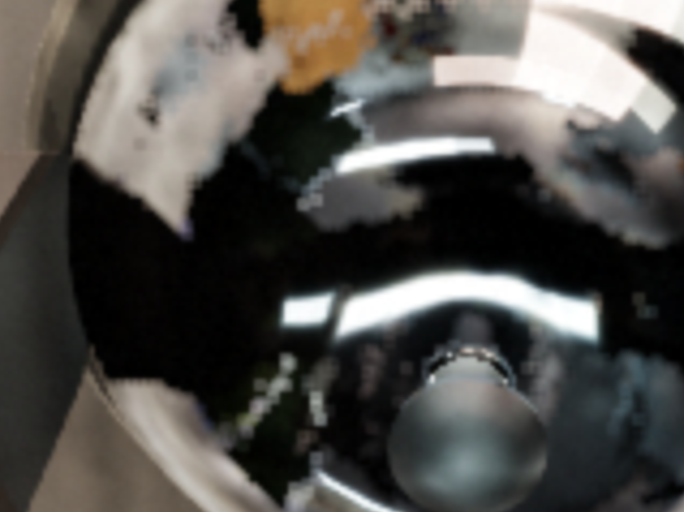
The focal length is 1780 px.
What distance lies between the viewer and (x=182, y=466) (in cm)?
15.0

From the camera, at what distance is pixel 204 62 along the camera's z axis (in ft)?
0.444

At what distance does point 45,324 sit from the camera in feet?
0.479

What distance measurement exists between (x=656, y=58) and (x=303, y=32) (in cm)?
2.6

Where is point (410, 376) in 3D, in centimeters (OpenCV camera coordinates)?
(0.5, 0.9, 13.0)

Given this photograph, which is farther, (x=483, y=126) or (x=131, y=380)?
(x=131, y=380)

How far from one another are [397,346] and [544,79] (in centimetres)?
2.2

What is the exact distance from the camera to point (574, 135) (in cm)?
12.5

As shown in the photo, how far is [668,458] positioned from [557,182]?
0.079 feet

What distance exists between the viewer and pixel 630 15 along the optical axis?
130 mm

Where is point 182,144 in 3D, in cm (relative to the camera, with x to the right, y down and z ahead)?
(-1.2, -0.8, 13.5)

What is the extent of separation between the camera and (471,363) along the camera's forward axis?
0.128 meters

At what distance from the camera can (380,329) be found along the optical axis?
12.8 centimetres

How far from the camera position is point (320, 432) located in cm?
13.3

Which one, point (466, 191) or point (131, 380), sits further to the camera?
point (131, 380)

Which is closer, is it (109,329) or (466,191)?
(466,191)

